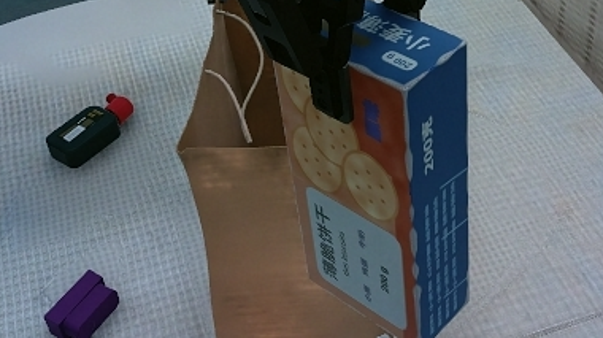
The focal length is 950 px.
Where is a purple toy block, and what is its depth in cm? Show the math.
Position in the image: (80, 311)
Edges: (65, 295), (98, 326)
Apparent span = sqrt((98 - 65)^2 + (326 - 295)^2) = 45 px
True span: about 4.4 cm
Depth = focal length * true span / apparent span = 950 * 4.4 / 45 = 92.9 cm
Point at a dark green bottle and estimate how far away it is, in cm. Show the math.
Position in the image: (80, 129)
Edges: (71, 119), (97, 153)
Apparent span = sqrt((97 - 71)^2 + (153 - 119)^2) = 43 px
True span: about 5.2 cm
Depth = focal length * true span / apparent span = 950 * 5.2 / 43 = 114.9 cm
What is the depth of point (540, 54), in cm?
121.3
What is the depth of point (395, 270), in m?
0.526
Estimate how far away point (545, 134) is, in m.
1.097
